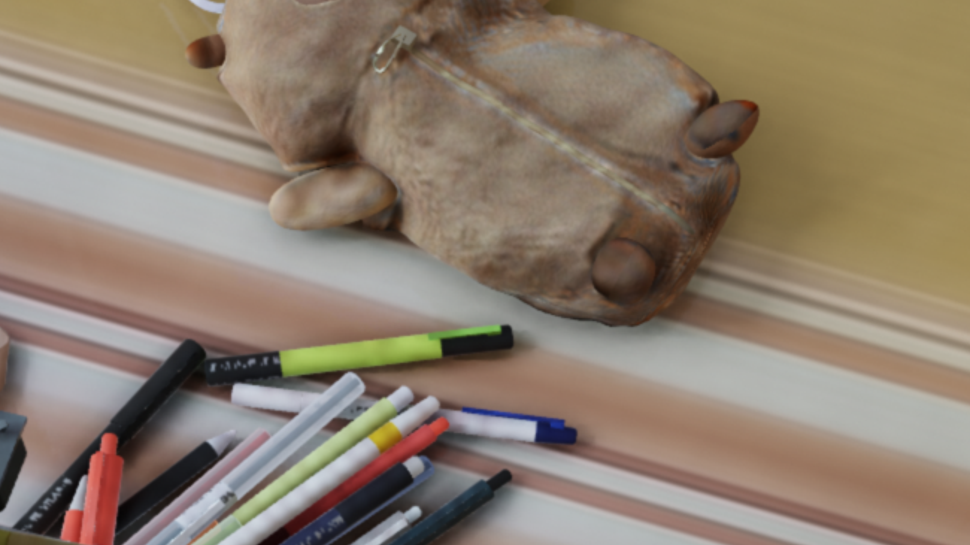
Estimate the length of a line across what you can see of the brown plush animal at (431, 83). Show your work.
Actual span ≈ 25.9 cm
Edge pixels: (204, 9), (740, 184)
Apparent span = √((740 - 204)² + (184 - 9)²) = 564 px
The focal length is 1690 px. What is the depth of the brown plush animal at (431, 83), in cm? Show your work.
Depth = focal length × actual span / apparent span = 1690 × 25.9 / 564 = 77.6 cm
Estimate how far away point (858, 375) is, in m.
0.78
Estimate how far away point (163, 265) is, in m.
0.77
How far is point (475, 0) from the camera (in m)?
0.76
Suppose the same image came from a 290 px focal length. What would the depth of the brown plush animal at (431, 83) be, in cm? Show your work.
Depth = focal length × actual span / apparent span = 290 × 25.9 / 564 = 13.3 cm
